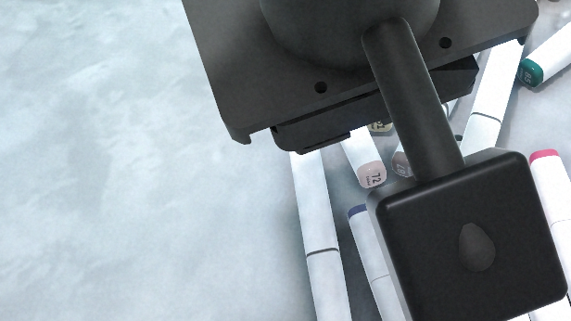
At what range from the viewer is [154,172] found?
0.36 meters

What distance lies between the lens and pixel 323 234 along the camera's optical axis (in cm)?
30.2

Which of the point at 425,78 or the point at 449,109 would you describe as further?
the point at 449,109

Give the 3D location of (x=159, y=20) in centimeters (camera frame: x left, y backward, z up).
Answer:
(7.7, -43.8, 8.6)

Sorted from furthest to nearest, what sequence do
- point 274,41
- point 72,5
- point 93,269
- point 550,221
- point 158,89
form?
point 72,5, point 158,89, point 93,269, point 550,221, point 274,41

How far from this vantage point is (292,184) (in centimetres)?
34.1

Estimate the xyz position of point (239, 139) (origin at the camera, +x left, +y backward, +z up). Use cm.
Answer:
(1.4, -21.9, 0.6)

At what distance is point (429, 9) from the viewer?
0.20 meters

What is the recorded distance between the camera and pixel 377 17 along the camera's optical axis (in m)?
0.19

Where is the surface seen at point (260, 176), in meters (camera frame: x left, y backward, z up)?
(0.012, -0.347, -0.008)

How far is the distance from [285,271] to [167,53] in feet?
0.55

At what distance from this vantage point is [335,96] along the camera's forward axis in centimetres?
21.1

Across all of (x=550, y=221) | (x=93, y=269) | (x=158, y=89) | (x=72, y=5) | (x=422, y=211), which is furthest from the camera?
(x=72, y=5)

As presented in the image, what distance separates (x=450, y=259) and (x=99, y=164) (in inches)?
9.48

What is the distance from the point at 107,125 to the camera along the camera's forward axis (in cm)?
39.1

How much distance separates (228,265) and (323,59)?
14.0 cm

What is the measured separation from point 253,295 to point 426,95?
0.504ft

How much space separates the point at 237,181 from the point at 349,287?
8.2 cm

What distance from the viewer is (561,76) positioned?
1.138 feet

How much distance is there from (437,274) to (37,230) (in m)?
0.24

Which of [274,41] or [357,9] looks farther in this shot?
[274,41]

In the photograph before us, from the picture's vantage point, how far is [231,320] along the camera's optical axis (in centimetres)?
30.3
